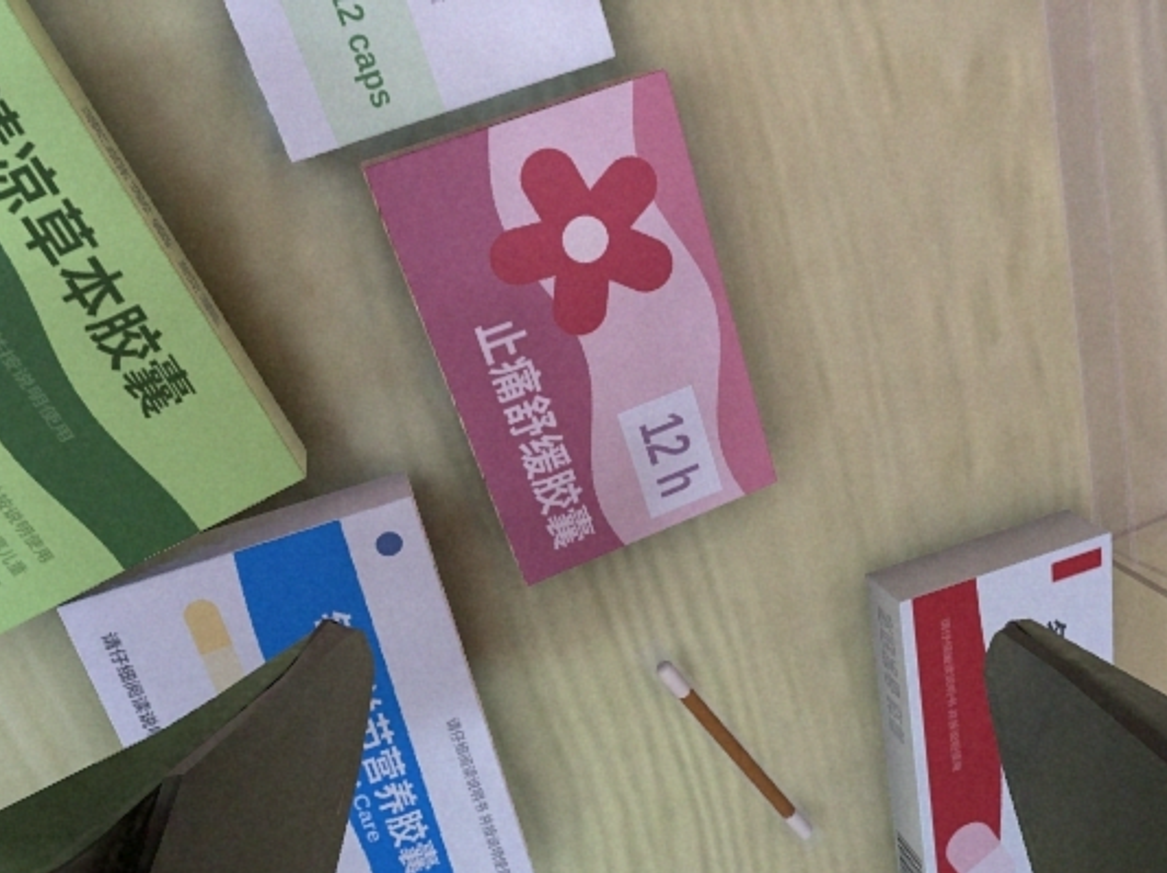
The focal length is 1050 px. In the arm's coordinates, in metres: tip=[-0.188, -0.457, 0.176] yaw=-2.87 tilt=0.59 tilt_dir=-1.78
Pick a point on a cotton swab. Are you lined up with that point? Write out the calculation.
Cotton swab: at (800, 821)
Where the gripper would land: (521, 399)
Gap right in the image: about 0.083 m
Gap up in the image: about -0.147 m
Image right, in the arm's axes = (cos(yaw), sin(yaw)) = (cos(-2.87), sin(-2.87)) = (-0.963, -0.268)
Image up, in the arm's axes = (-sin(yaw), cos(yaw)) = (0.268, -0.963)
Move = gap right * image right + gap up * image up = 0.083 * (-0.963, -0.268) + (-0.147) * (0.268, -0.963) = (-0.119, 0.119) m
Goal = tip + move = (-0.188, -0.457) + (-0.119, 0.119) = (-0.307, -0.338) m
Distance to move = sqrt((-0.119)^2 + 0.119^2) = 0.168 m
Lined up (within 0.02 m)? 0.168 >= 0.02, so no
